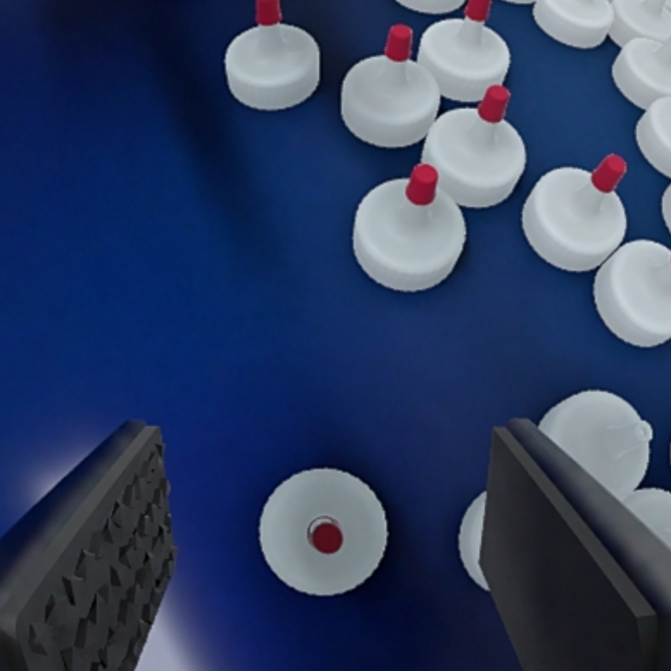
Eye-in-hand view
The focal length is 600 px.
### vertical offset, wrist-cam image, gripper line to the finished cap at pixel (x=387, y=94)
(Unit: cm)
up by 8.6 cm

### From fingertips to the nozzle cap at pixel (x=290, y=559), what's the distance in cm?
6.2 cm

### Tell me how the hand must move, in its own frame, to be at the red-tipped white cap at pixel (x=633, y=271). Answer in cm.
right by 9.5 cm, then up by 3.1 cm, then forward by 8.7 cm

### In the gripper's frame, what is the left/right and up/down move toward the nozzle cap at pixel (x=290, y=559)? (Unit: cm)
left by 1.0 cm, then down by 4.0 cm

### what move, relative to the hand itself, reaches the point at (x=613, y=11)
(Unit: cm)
right by 12.1 cm, then up by 14.3 cm, then forward by 15.1 cm

